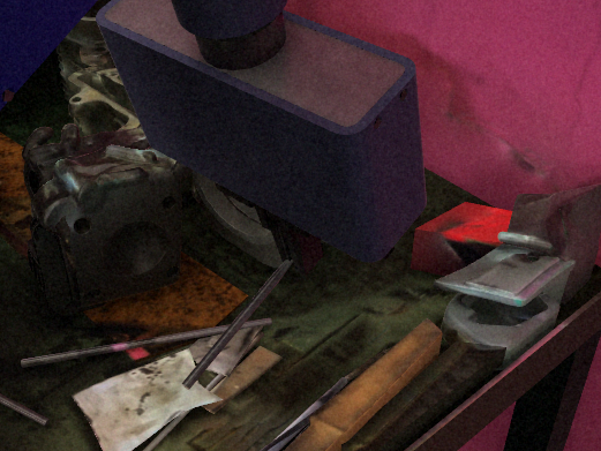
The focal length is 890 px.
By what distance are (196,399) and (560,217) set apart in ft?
0.838

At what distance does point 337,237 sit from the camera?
15.33 inches

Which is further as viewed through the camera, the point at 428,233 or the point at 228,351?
the point at 428,233

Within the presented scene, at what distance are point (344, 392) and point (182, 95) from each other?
21.2cm

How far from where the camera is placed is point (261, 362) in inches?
22.21

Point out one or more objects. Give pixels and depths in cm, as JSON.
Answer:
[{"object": "white paper sheet", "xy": [124, 422], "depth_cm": 52.2}, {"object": "dark grey rod", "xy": [194, 376], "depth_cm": 45.3}, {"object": "tan card", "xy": [246, 378], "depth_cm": 55.4}]

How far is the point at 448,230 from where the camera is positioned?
24.10 inches

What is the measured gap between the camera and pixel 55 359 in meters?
0.559

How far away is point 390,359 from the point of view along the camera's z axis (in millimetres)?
532

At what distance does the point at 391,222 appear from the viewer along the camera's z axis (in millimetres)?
381

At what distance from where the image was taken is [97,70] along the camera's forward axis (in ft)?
2.334

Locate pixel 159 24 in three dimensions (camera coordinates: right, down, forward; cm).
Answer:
(-6.2, -8.8, 38.5)

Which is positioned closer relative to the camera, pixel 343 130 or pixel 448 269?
pixel 343 130

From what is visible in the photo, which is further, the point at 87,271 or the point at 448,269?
the point at 448,269

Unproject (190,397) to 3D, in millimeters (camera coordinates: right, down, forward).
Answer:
(-66, 104, 535)

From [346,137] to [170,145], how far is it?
138mm

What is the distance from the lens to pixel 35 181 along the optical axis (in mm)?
575

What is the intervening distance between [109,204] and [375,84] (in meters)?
0.247
